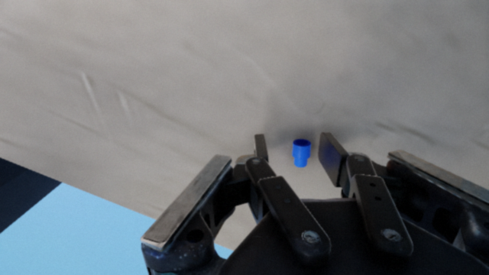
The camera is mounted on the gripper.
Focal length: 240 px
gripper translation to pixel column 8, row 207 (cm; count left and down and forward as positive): [38, 16, 12]
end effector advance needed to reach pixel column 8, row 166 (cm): 13
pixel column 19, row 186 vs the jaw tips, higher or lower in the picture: lower
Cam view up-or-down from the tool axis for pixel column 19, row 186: down
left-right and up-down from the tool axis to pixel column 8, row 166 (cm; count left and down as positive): [37, 10]
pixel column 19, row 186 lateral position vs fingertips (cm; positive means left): 37
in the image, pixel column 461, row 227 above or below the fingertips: below
